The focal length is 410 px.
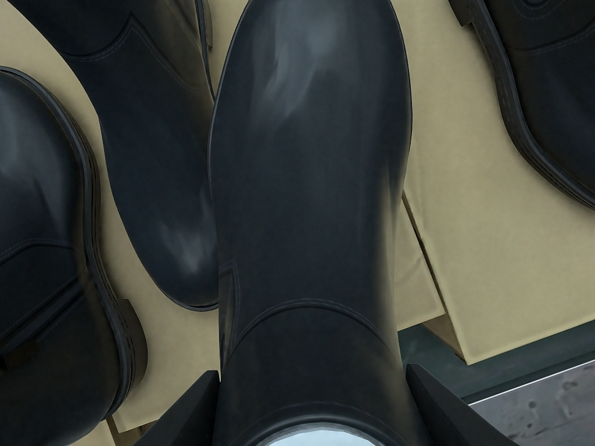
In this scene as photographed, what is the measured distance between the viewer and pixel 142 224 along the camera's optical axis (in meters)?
0.249

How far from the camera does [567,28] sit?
0.730ft

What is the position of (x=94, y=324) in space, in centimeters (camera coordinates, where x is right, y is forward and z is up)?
(-12.3, 24.5, -6.2)

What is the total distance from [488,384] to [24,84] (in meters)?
0.484

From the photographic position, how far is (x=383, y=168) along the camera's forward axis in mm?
153

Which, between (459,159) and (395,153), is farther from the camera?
(459,159)

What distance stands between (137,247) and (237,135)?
13.4cm

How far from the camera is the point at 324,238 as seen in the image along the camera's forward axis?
120mm

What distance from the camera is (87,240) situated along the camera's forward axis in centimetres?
27.5

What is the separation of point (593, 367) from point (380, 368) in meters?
0.443

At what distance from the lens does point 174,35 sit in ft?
0.690

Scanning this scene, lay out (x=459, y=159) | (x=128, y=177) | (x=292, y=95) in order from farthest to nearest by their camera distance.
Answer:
(x=459, y=159) → (x=128, y=177) → (x=292, y=95)

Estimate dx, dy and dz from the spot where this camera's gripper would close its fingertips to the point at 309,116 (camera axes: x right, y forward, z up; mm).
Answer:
(0, 43, 81)

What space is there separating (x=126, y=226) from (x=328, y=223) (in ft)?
0.592

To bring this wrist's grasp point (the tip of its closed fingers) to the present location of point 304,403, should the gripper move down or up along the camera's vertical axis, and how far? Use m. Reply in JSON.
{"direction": "up", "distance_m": 0.017}

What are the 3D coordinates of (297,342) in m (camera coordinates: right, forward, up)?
(0.000, 0.077, -0.023)

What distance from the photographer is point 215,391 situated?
3.90 inches

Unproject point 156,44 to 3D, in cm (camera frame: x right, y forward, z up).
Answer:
(-6.8, 19.5, 8.6)

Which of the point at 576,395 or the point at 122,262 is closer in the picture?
the point at 122,262

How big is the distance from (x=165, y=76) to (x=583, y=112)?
240 mm

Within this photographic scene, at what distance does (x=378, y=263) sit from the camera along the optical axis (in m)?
0.125

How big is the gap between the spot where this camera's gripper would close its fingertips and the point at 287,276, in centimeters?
2.9

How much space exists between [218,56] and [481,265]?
0.797 ft

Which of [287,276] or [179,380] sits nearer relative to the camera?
[287,276]

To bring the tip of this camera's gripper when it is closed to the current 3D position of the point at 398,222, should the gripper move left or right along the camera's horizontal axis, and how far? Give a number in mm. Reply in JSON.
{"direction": "right", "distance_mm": 70}

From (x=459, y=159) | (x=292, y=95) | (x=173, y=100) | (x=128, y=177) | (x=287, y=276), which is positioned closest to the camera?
(x=287, y=276)

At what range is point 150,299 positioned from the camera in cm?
30.0
